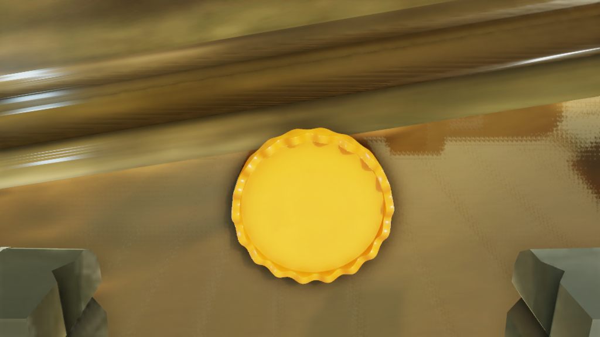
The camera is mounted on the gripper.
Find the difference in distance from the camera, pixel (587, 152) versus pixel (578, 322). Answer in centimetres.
Roughly 5.6 centimetres
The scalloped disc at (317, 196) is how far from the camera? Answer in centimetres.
Roughly 10.6 centimetres
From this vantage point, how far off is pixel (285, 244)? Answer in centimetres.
Roughly 10.9 centimetres
